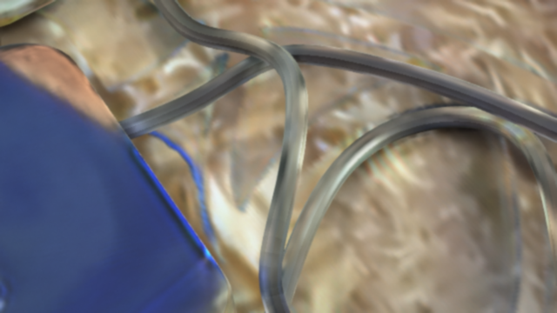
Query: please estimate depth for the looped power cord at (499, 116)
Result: 79.1 centimeters
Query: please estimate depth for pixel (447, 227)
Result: 78.3 centimeters
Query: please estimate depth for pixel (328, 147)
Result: 82.0 centimeters
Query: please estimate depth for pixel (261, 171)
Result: 81.6 centimeters
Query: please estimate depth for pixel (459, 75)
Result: 83.8 centimeters
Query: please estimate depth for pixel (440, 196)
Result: 79.5 centimeters
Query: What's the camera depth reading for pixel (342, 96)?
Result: 83.9 centimeters
